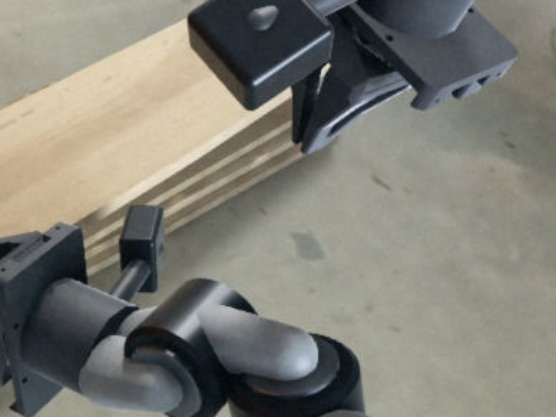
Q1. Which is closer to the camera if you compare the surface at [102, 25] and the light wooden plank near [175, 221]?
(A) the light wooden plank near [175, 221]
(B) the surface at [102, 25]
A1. A

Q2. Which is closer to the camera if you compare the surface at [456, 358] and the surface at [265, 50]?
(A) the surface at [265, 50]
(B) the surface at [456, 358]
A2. A

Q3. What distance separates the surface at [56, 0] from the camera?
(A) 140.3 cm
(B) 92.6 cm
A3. B

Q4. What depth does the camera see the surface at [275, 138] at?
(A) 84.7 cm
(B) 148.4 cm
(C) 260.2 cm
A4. A

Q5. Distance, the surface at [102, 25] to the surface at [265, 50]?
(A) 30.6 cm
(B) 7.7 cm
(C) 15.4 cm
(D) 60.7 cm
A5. D

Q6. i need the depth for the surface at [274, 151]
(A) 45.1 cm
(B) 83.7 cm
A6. B

